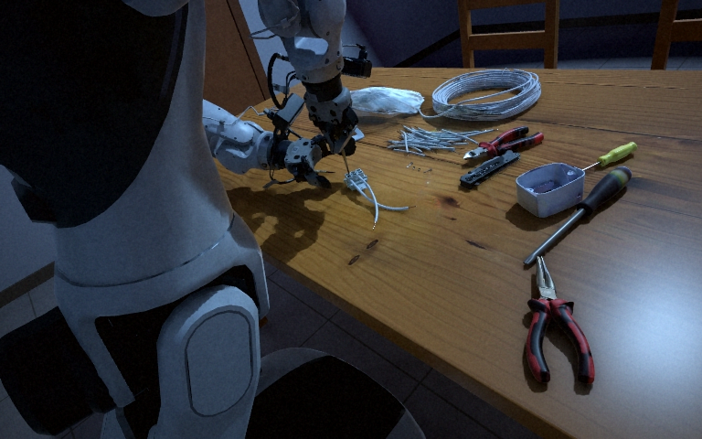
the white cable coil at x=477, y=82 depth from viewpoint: 104.2 cm
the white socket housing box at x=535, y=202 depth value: 58.5 cm
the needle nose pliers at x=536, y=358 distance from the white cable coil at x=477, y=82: 82.3 cm
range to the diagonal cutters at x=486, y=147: 76.7 cm
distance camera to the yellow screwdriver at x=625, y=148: 64.9 cm
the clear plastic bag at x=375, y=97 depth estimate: 98.8 cm
